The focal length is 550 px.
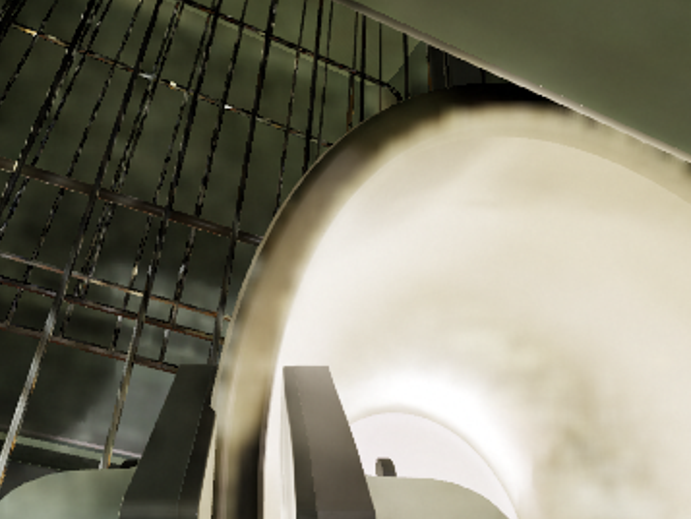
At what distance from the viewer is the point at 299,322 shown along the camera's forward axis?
144mm

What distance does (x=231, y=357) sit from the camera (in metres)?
0.06

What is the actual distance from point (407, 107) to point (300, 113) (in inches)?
22.92

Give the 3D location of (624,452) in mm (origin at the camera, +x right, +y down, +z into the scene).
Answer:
(83, 60, 185)

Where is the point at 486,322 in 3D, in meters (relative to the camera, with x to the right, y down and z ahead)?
(0.042, 0.020, 0.185)

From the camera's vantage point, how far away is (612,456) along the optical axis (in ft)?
0.61

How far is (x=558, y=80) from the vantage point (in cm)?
11.1

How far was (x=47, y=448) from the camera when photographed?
14.79 inches

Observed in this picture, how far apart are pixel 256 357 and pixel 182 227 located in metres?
0.46

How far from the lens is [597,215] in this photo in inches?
6.21

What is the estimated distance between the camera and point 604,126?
13.5 cm

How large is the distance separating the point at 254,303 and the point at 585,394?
15.2 centimetres

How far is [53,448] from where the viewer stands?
0.37 m

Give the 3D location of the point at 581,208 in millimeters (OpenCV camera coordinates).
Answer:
(59, -13, 156)

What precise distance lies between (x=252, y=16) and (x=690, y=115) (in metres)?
0.59

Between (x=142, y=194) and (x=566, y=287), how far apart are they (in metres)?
0.42

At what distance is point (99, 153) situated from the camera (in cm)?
49.5
